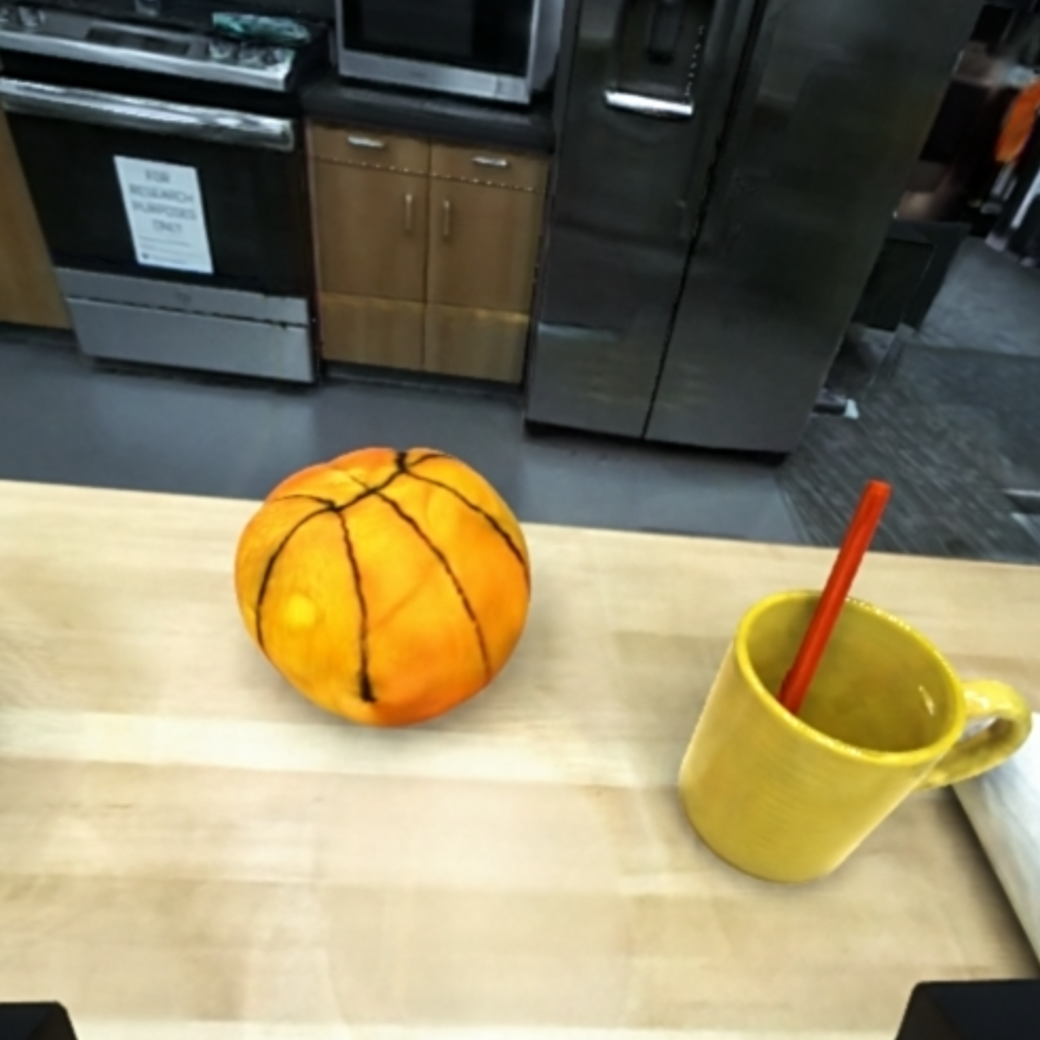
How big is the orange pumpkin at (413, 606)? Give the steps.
Physical size ≈ 12.7 cm
Endpoints: (286, 480), (489, 682)
Size in pixels = √((489 - 286)² + (682 - 480)²) = 286 px
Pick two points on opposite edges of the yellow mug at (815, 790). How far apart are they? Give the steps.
Physical size ≈ 12.3 cm
Endpoints: (761, 879), (915, 629)
Size in pixels = √((915 - 761)² + (879 - 629)²) = 294 px
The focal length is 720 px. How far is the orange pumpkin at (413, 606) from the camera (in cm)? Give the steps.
Depth = focal length · physical size / size in pixels = 720 · 12.7 / 286 = 32.0 cm
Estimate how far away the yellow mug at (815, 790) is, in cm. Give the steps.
Depth = focal length · physical size / size in pixels = 720 · 12.3 / 294 = 30.1 cm
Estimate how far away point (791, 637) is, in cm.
32.0
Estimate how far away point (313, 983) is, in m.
0.27
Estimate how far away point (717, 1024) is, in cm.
27.5
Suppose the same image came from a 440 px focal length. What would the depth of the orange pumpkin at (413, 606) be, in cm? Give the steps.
Depth = focal length · physical size / size in pixels = 440 · 12.7 / 286 = 19.5 cm
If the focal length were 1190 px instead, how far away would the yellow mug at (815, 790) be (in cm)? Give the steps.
Depth = focal length · physical size / size in pixels = 1190 · 12.3 / 294 = 49.8 cm
